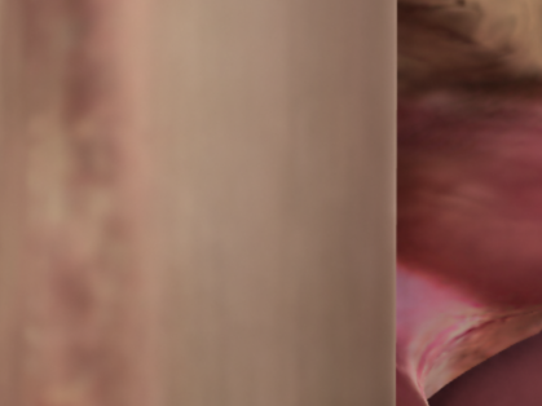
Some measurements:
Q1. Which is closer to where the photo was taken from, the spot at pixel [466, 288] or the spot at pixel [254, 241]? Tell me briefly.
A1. The spot at pixel [254, 241], by the look of it.

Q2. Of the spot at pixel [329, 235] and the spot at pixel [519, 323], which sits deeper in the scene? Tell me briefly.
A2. Probably the spot at pixel [519, 323].

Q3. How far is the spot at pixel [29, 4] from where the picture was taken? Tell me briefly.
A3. Close to 9.3 cm.

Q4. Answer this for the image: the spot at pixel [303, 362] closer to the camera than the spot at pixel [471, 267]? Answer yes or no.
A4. yes

